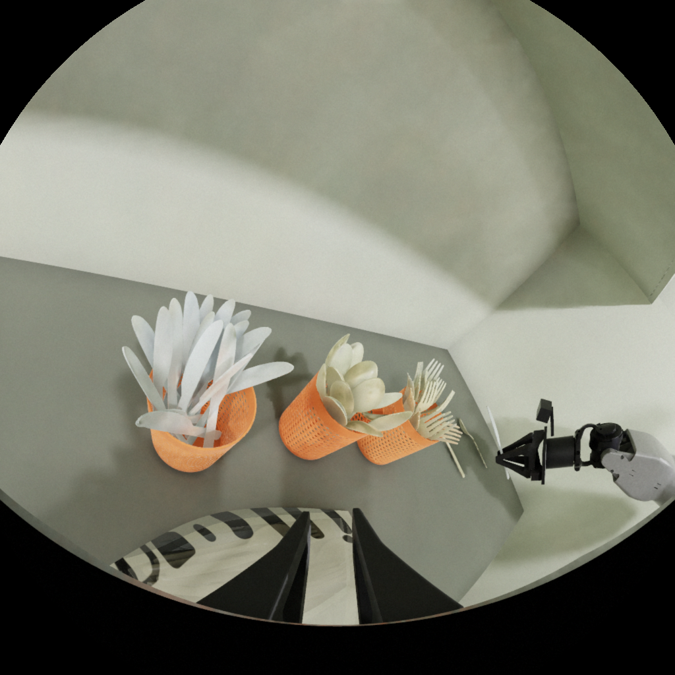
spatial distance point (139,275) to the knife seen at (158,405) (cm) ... 26.1
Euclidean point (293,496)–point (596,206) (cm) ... 82.7
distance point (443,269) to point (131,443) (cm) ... 59.9
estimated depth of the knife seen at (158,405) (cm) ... 16.8
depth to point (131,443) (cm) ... 20.3
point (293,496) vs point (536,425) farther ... point (536,425)
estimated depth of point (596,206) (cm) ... 35.8
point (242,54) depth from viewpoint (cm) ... 14.8
